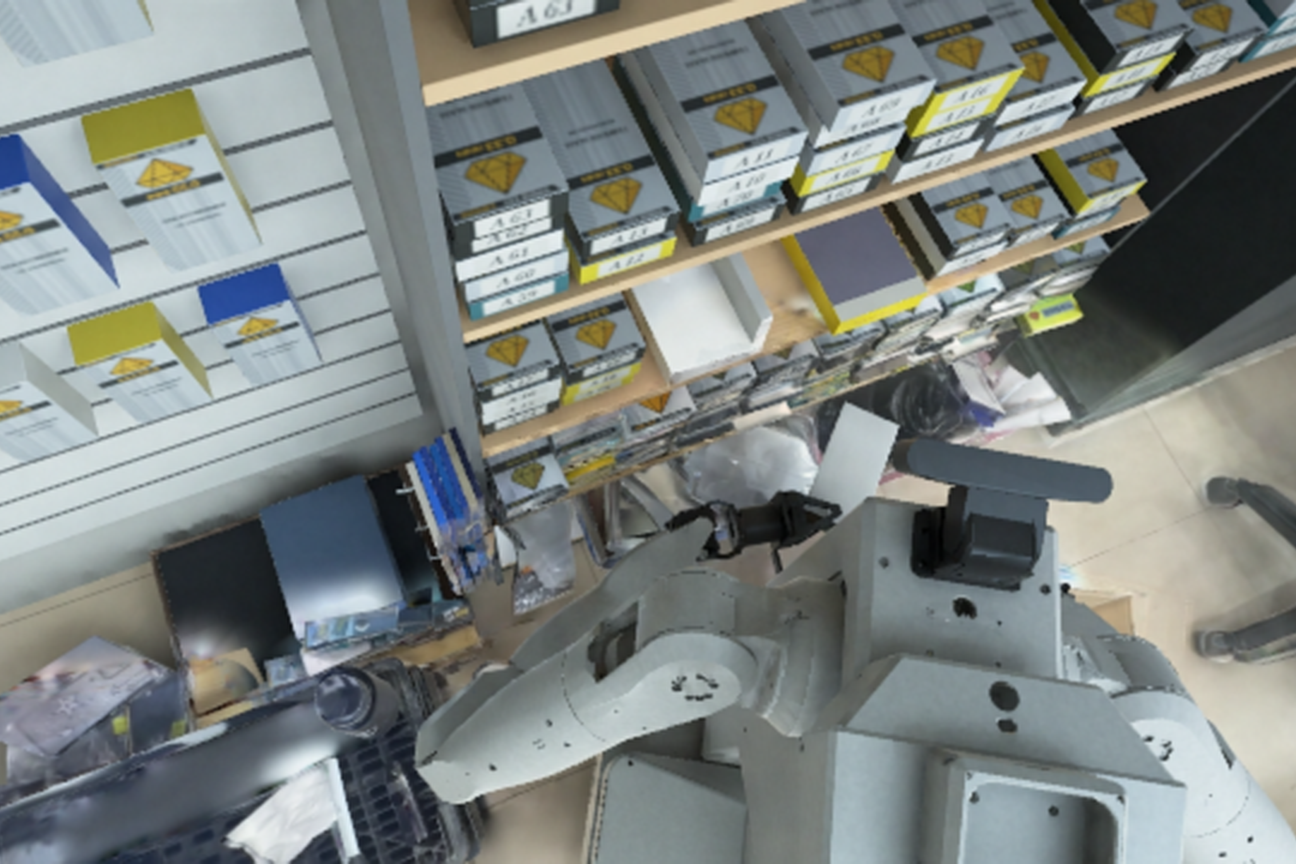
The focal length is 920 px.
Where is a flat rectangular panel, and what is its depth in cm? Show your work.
Position in the image: (872, 445)
Edge pixels: (823, 455), (880, 478)
Size in pixels = sqrt((880 - 823)^2 + (478 - 455)^2) = 61 px
True size ≈ 9.0 cm
Depth = focal length * true size / size in pixels = 920 * 9.0 / 61 = 135.7 cm
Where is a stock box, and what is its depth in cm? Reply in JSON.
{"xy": [1146, 82], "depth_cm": 96.8}
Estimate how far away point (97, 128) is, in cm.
81.3
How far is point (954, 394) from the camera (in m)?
1.68
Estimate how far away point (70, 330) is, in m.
1.07
